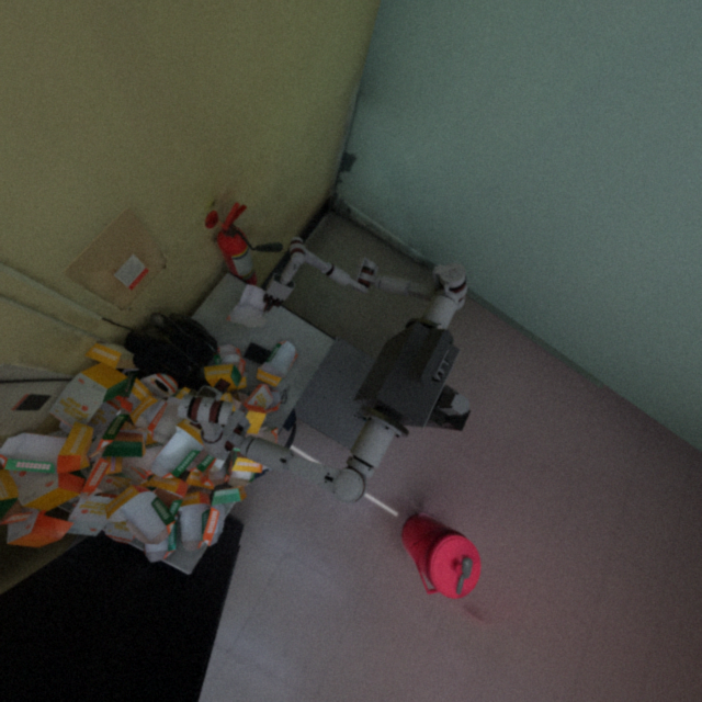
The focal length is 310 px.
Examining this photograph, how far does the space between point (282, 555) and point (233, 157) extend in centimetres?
219.9

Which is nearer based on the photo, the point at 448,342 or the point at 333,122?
the point at 448,342

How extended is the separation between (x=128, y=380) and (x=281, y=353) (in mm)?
568

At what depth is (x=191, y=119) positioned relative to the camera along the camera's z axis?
791 mm

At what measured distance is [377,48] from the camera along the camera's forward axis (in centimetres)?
153.0

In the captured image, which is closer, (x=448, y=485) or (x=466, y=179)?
(x=466, y=179)

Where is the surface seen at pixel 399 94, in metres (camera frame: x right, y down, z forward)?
(0.263, -1.381, 1.658)

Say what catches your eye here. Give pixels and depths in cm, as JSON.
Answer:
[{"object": "round container lid", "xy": [450, 574], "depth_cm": 172.5}, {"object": "pink container", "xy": [428, 531], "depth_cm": 191.7}, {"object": "takeaway box", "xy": [115, 360], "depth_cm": 93.6}, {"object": "half folded cardboard box", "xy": [255, 295], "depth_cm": 132.0}]

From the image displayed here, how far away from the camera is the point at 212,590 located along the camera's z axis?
1.197 meters

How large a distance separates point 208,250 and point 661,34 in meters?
1.800

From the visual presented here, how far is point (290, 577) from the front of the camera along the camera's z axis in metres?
1.981

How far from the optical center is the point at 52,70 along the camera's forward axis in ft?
1.594

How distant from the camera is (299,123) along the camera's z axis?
4.406 ft

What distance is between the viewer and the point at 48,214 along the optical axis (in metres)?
0.607

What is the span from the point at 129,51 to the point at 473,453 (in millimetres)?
2690

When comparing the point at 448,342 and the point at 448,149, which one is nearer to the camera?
the point at 448,342

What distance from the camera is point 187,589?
3.680 ft

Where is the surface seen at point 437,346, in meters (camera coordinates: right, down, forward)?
(0.208, -0.012, 0.742)
